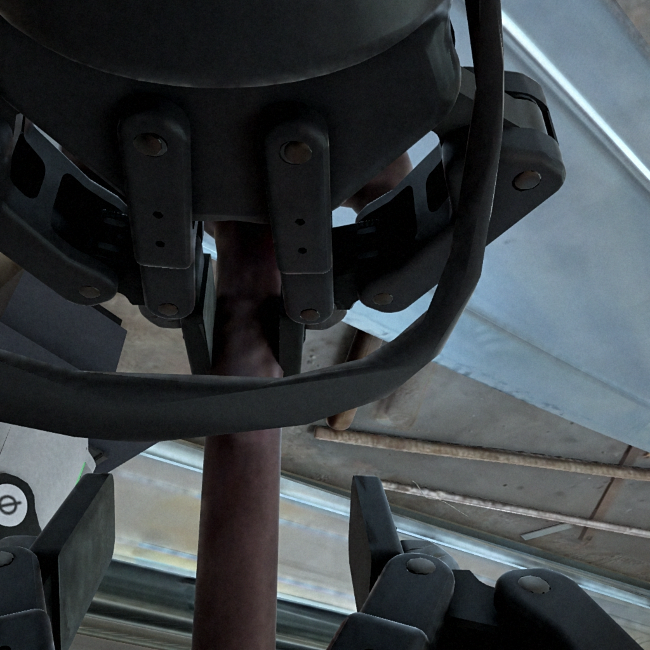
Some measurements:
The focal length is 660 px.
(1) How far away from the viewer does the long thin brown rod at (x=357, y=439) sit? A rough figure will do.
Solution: ~93 centimetres
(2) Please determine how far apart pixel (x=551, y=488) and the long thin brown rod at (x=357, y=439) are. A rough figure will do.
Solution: ~35 centimetres
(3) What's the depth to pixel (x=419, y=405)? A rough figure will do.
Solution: ~91 centimetres
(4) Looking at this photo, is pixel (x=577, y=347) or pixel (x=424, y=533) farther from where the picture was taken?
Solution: pixel (x=424, y=533)
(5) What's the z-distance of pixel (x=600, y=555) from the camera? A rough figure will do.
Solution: ~122 centimetres
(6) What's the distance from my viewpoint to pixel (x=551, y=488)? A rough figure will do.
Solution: ~106 centimetres
